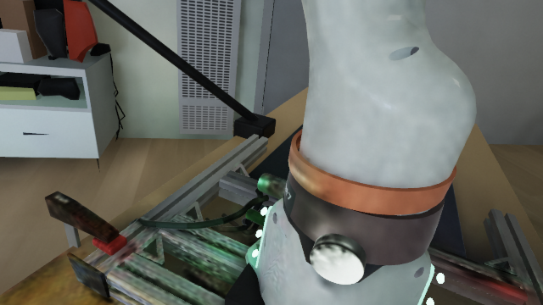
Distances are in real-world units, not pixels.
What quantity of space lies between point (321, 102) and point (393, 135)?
49mm

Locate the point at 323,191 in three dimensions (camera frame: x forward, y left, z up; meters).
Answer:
(0.198, -0.034, -0.025)

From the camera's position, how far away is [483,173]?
721 millimetres

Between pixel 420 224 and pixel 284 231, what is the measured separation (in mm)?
107

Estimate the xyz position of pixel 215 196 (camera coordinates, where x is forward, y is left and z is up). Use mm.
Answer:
(501, 93, -74)

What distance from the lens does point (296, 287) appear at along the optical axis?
0.246m

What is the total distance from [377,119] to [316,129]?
4.4 cm

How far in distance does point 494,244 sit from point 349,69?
18.59 inches

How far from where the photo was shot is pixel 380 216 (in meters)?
0.190

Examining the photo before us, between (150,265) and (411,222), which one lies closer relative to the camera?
(411,222)

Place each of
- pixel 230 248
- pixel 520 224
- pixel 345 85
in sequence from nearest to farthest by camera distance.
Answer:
pixel 345 85
pixel 230 248
pixel 520 224

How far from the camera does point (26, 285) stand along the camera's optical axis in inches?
12.95

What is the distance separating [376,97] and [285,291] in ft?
0.594

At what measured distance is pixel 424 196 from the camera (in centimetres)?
18.5

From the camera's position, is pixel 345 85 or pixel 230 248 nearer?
pixel 345 85

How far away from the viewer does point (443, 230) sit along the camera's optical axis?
0.486 metres

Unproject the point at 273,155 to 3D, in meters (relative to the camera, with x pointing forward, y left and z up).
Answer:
(0.634, -0.004, -0.006)

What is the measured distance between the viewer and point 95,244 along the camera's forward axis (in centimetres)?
33.4

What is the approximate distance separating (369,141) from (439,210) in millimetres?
81

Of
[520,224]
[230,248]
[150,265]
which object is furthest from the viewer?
[520,224]

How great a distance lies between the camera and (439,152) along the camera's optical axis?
0.175 m

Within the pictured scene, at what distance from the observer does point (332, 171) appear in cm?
19.6
